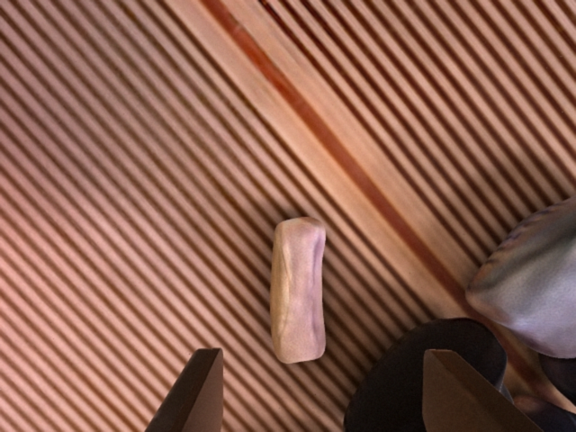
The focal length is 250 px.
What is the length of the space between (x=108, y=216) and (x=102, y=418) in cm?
11.8

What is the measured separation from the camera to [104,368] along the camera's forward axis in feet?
0.465

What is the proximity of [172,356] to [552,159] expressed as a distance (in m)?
0.236

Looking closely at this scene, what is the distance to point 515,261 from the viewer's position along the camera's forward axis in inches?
4.52

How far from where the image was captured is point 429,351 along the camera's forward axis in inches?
2.40

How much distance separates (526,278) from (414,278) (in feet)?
0.149

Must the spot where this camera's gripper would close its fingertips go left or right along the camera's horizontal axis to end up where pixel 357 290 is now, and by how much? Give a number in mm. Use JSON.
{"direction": "right", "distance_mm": 30}

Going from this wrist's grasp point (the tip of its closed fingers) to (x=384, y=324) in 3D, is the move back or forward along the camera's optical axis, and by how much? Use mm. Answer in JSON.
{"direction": "forward", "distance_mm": 72}

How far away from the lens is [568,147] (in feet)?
0.436

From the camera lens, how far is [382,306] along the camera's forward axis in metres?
0.139

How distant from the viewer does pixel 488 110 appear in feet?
0.433

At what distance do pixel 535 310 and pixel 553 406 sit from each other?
6.3 centimetres

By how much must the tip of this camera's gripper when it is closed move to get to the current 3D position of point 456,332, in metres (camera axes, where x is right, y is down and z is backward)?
(0.069, 0.011, -0.047)

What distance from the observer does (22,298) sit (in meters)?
0.139

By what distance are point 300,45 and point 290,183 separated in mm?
72

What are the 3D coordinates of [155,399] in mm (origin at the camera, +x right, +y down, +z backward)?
(-77, 106, -143)

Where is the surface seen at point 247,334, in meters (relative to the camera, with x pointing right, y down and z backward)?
(-0.023, 0.067, -0.140)

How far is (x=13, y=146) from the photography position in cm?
13.4

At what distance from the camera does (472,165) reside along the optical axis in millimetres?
134

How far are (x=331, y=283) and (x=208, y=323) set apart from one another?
7.3cm

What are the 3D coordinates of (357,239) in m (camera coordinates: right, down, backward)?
(0.038, 0.013, -0.137)

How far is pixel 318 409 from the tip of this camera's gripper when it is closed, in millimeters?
102
